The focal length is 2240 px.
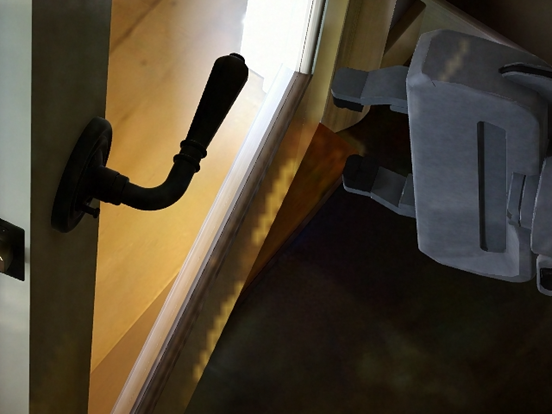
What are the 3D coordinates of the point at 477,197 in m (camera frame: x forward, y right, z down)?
(1.253, 0.113, -0.005)

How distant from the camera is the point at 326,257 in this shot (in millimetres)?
2336

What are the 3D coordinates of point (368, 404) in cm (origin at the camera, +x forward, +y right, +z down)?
(225.4, 9.3, 19.8)

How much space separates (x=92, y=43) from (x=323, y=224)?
119.3 cm

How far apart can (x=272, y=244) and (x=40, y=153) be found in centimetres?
115.9

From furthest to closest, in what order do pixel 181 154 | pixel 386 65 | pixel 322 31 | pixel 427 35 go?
1. pixel 386 65
2. pixel 322 31
3. pixel 181 154
4. pixel 427 35

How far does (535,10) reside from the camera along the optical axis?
7.598 feet

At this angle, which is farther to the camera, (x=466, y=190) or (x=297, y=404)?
(x=297, y=404)

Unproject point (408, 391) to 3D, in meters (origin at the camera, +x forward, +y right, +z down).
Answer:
(2.266, 0.134, 0.186)

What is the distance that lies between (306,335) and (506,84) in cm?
114.5

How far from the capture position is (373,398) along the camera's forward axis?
88.88 inches

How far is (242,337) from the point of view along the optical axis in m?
2.28

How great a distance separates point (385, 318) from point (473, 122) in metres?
1.13

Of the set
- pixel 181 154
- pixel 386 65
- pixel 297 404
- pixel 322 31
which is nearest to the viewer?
pixel 181 154

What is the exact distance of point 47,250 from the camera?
1.26 m

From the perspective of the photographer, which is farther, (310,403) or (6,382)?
(310,403)

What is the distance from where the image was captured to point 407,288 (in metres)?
2.33

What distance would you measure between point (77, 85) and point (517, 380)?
1.18m

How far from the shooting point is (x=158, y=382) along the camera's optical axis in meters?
1.96

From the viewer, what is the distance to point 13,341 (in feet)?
4.34

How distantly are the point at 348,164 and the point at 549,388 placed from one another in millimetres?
1029

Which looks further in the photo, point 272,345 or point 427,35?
point 272,345

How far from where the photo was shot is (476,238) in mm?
1294
